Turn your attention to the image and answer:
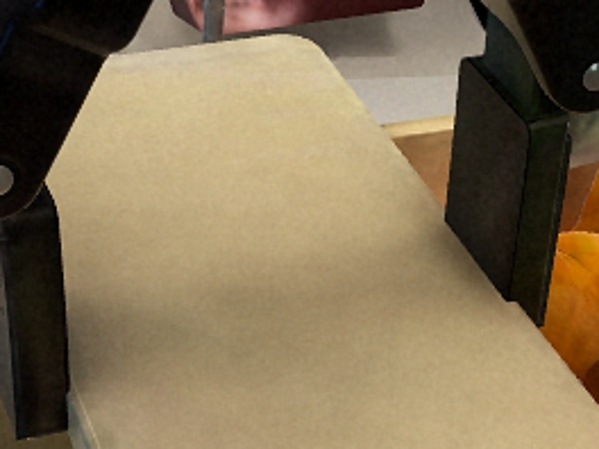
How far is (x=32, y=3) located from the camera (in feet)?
0.58

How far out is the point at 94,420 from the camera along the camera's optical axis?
0.21 metres

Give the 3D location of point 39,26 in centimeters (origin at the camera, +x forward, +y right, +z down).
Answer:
(17.7, -2.8, -2.2)

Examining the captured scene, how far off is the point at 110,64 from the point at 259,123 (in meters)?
0.03

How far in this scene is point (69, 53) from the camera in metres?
0.18

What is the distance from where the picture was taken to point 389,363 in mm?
221

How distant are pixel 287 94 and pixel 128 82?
2.7cm

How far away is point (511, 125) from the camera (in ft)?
0.73

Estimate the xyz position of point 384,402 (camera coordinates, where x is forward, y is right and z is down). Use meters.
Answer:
(0.214, 0.011, 0.024)

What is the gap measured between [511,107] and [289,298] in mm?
42

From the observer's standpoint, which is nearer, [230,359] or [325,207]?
[230,359]

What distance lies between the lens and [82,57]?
0.18 meters

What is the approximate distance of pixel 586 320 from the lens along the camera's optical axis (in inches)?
10.75

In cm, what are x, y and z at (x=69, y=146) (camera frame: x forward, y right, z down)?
(26.2, -3.7, -1.3)

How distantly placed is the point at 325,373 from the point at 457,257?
0.04 meters

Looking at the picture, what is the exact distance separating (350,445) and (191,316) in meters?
0.03

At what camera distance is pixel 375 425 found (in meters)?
0.21

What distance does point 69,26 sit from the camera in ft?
0.58
